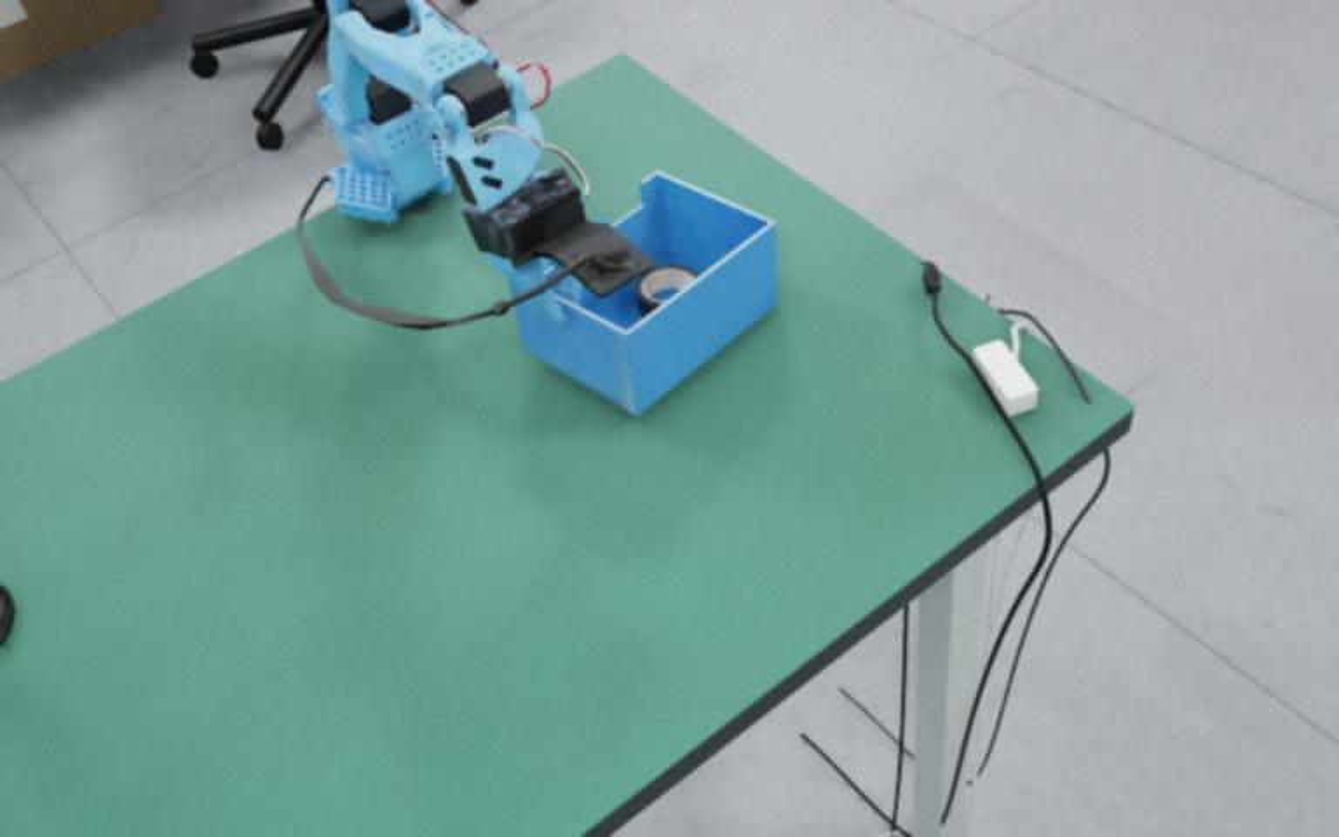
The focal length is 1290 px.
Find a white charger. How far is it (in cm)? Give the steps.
Pixel: (1010, 377)
Opposite edges: (987, 343), (1027, 409)
Size in the image = sqrt((1027 - 987)^2 + (409 - 343)^2) = 77 px
Real size: about 5.7 cm
Distance from the camera = focal length * real size / size in the image = 1290 * 5.7 / 77 = 95.5 cm
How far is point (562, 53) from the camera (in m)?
2.68
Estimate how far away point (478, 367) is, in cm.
100.2
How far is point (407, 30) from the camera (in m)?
0.96
